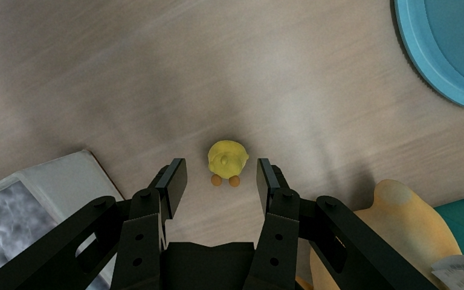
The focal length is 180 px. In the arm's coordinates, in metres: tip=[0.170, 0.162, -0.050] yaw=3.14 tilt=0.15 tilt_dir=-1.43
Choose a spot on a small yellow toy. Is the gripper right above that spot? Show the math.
Small yellow toy: pixel (225, 156)
Going straight down, the gripper lands at: (222, 166)
Offset right in the image ≈ 0.002 m
Offset up in the image ≈ 0.007 m
Image right, in the arm's axes = (cos(yaw), sin(yaw)) = (cos(3.14), sin(3.14)) = (-1.000, 0.002)
Image up, in the arm's axes = (-sin(yaw), cos(yaw)) = (-0.002, -1.000)
Move = offset right * image right + offset up * image up = 0.002 * (-1.000, 0.002) + 0.007 * (-0.002, -1.000) = (-0.002, -0.007) m
Target = tip + move = (0.170, 0.162) + (-0.002, -0.007) = (0.168, 0.155) m
Distance to move = sqrt((-0.002)^2 + (-0.007)^2) = 0.007 m
Lined up (within 0.02 m)? 0.007 < 0.02, so yes
